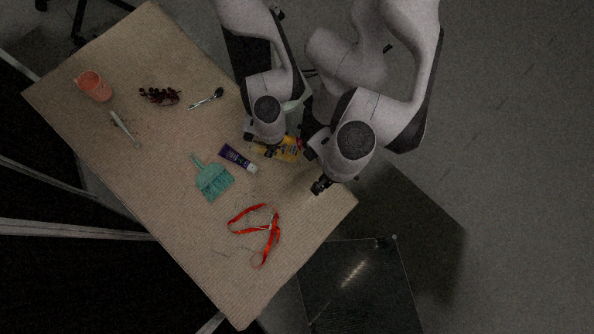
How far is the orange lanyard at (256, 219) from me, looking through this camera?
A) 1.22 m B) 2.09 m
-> A
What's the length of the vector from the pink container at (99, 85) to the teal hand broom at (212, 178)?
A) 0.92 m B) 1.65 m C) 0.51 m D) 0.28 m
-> C
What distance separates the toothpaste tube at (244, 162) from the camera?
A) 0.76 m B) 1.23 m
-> B
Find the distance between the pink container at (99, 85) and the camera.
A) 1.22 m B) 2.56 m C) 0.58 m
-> A
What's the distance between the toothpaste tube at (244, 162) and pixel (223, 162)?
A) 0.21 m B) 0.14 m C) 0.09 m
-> C
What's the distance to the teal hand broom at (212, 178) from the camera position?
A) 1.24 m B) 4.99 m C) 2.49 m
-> A
